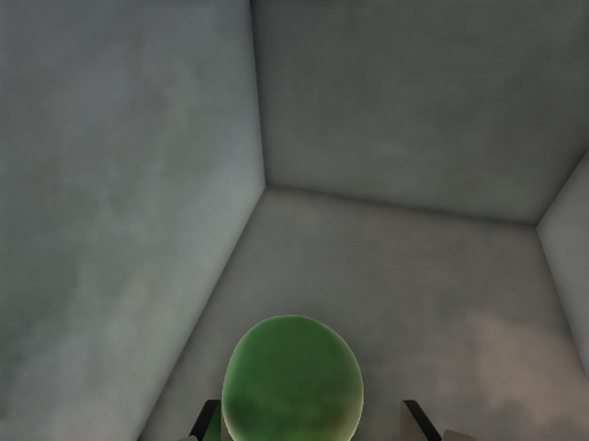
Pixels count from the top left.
How far from the green toy food @ column 305, row 401 is the spot at pixel column 366, row 431? [cm]
=> 6.3
What is the direct line distance between the spot at pixel column 304, row 399 and the spot at pixel column 51, row 399? [cm]
=> 9.4
How far are the spot at pixel column 99, row 417 and the spot at pixel column 277, row 162 from each other? [cm]
=> 22.6
